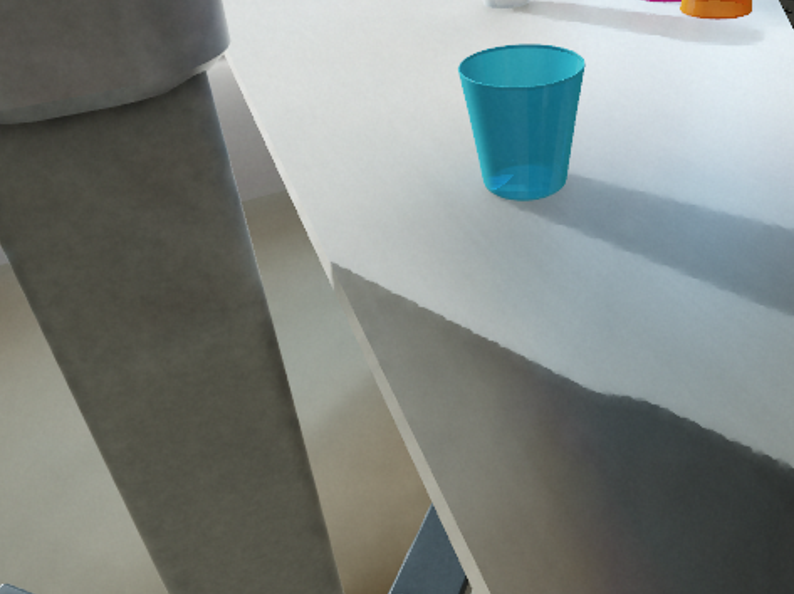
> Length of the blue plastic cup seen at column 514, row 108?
104 mm
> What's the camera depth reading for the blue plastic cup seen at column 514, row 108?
398 mm
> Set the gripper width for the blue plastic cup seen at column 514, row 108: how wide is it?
64 mm
